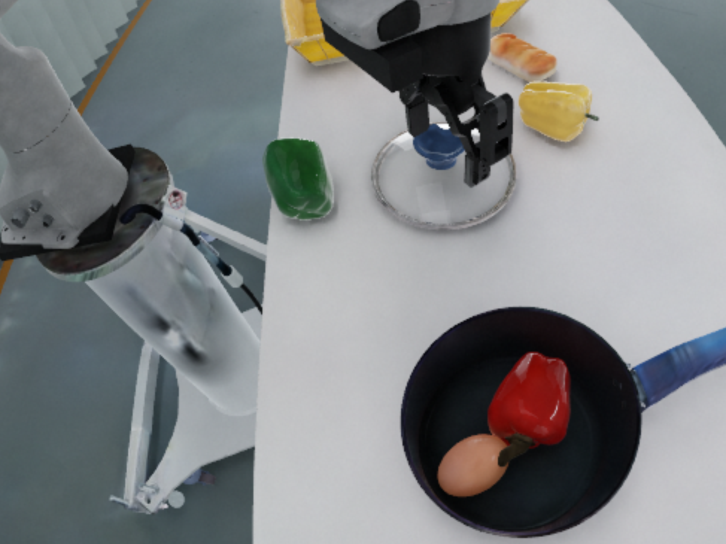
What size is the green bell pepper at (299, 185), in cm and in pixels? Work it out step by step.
Real size: about 9.3 cm
Endpoints: (291, 137), (306, 220)
Size in the image = sqrt((306 - 291)^2 + (220 - 137)^2) = 84 px
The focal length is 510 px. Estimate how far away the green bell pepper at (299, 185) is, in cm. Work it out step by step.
Distance = focal length * real size / size in the image = 510 * 9.3 / 84 = 56.5 cm
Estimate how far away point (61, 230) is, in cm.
58.9
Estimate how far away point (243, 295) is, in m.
1.41
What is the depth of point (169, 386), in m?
1.24
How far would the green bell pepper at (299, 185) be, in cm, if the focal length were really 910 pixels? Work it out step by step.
Distance = focal length * real size / size in the image = 910 * 9.3 / 84 = 100.8 cm
